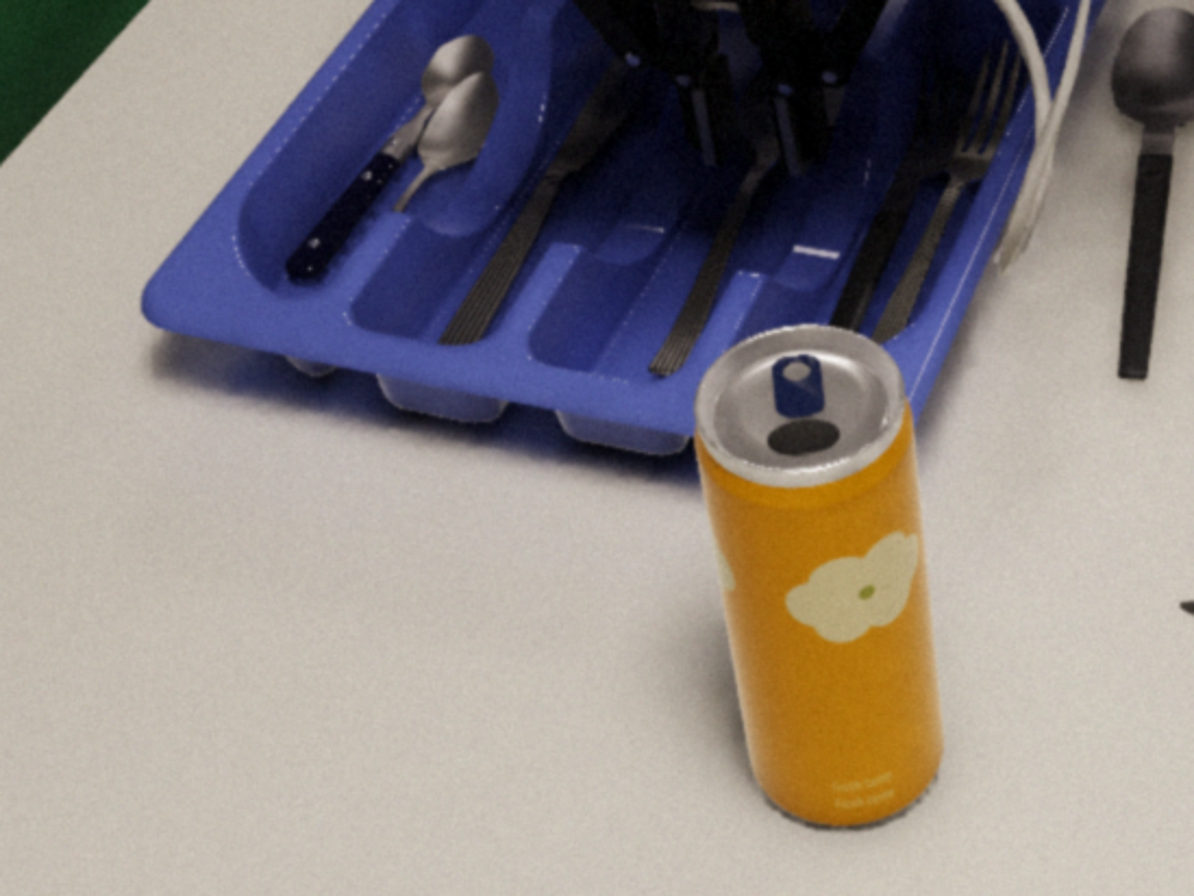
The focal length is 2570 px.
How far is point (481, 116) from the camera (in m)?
1.011
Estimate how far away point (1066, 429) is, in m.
0.854
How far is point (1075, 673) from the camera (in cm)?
77.5
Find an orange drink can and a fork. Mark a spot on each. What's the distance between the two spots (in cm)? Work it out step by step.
Orange drink can: pixel (799, 409), depth: about 67.0 cm
Fork: pixel (962, 170), depth: about 95.3 cm
Difference across the image: about 9.2 cm
Depth difference = 95.3 - 67.0 = 28.3 cm
Total distance = sqrt(difference across the image^2 + depth difference^2) = sqrt(9.2^2 + 28.3^2) = 29.8 cm
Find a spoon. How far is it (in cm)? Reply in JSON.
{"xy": [1160, 88], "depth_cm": 98.7}
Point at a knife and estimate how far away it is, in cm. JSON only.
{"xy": [620, 98], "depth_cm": 101.6}
